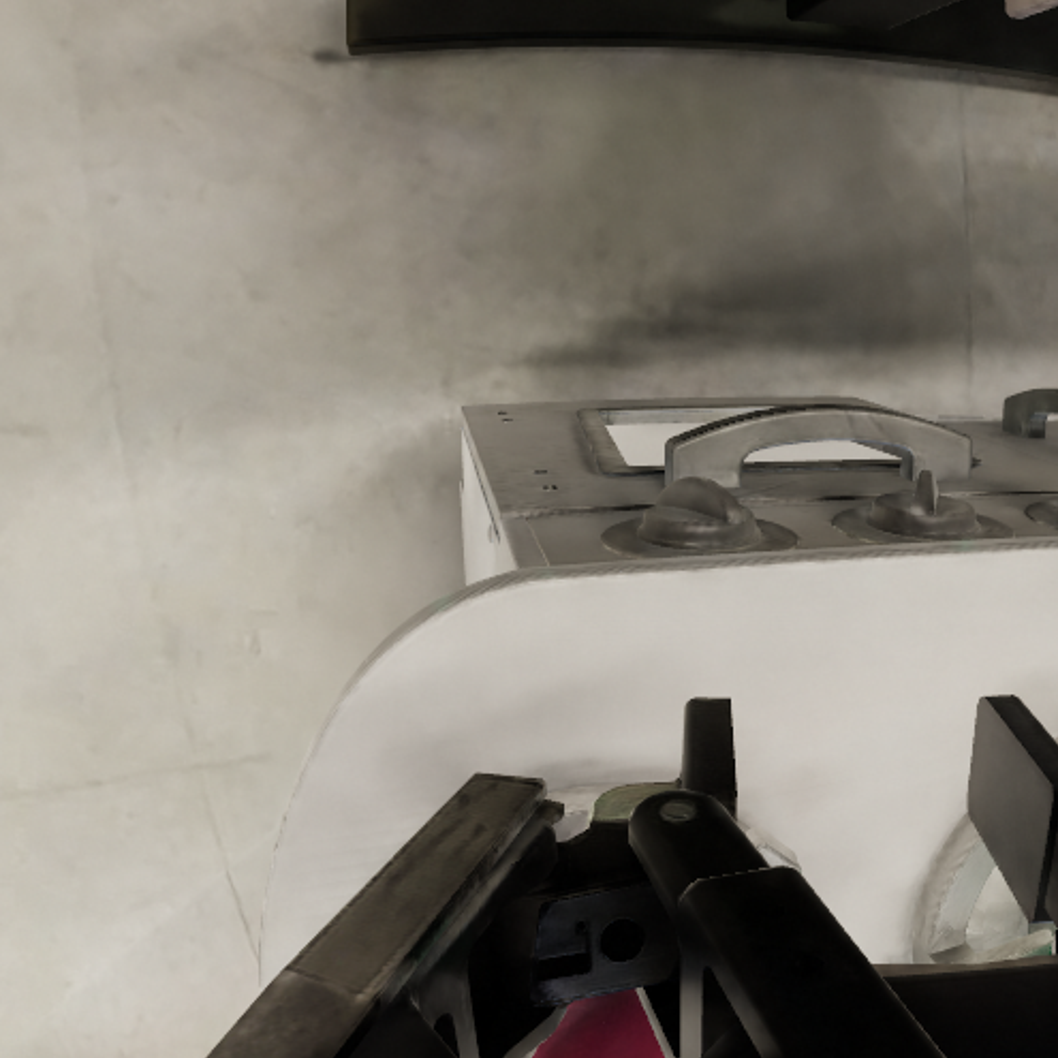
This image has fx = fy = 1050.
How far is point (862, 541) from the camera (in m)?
0.317
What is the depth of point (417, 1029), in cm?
8.2
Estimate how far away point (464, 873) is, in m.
0.100
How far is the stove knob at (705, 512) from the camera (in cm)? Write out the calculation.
Real span: about 3.3 cm
Edge pixels: (643, 512), (753, 512)
Apparent span = 753 - 643 = 110 px
Distance from the camera = focal length * real span / apparent span = 1050 * 3.3 / 110 = 31.5 cm
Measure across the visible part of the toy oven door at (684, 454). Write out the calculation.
Real span: about 19.9 cm
Edge pixels: (476, 470), (972, 434)
Apparent span = sqrt((972 - 476)^2 + (470 - 434)^2) = 497 px
